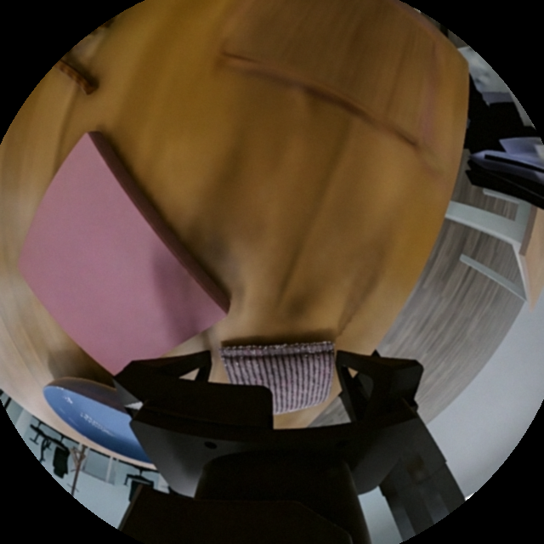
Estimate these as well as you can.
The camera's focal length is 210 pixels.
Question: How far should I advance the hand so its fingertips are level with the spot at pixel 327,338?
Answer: 1.4 cm.

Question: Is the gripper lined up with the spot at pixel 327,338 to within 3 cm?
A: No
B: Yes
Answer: A

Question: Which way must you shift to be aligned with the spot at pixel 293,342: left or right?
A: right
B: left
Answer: A

